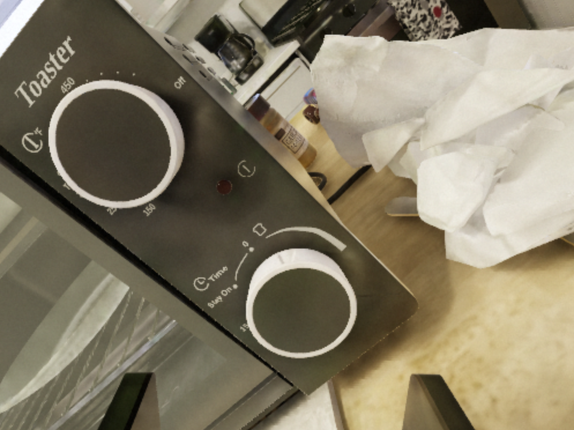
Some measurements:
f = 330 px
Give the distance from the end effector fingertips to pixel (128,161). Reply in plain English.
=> The separation between the fingertips and pixel (128,161) measures 8.1 centimeters.
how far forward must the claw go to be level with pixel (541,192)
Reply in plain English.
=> The forward distance from the fingertips along the gripper's pointing direction to pixel (541,192) is 3.4 centimeters.
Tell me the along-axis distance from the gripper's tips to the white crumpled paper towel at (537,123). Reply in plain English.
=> Moving straight along its axis, the tool tip reaches the level of the white crumpled paper towel at (537,123) after 6.1 centimeters.
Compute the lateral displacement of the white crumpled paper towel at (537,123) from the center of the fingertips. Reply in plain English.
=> With respect to the gripper tips, the lateral displacement of the white crumpled paper towel at (537,123) is 10.5 centimeters to the right.
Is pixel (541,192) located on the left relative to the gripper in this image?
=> no
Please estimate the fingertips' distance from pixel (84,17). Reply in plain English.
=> Straight-line range from the fingertips to pixel (84,17): 13.2 centimeters.
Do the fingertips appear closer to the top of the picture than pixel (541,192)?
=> No.
